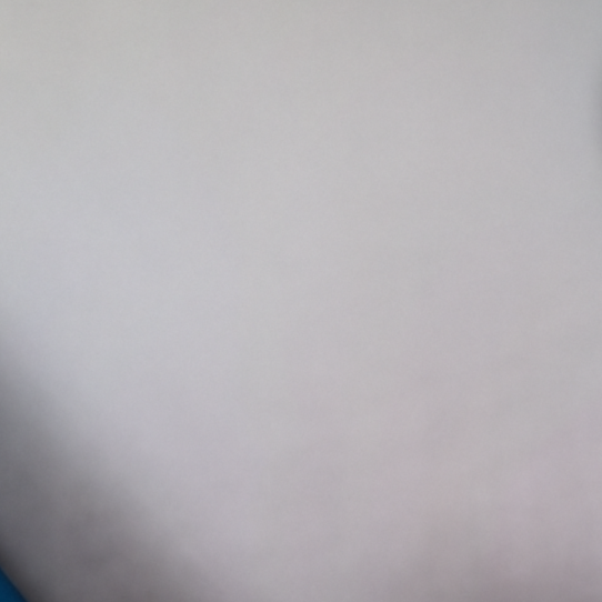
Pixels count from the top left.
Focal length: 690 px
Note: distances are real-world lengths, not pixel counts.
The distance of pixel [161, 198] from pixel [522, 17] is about 92 mm.
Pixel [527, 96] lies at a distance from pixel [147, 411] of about 107 mm.
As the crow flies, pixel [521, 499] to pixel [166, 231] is 92 mm.
